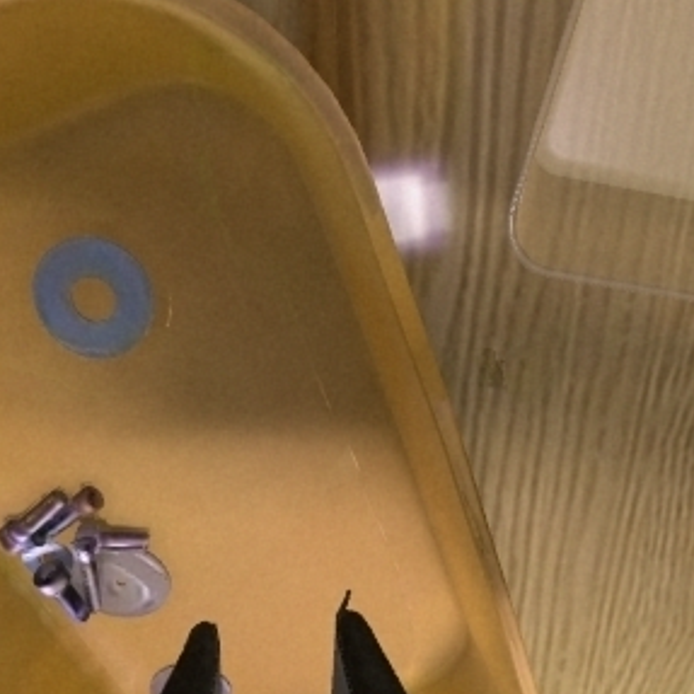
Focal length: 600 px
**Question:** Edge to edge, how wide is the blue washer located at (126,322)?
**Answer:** 3.3 centimetres

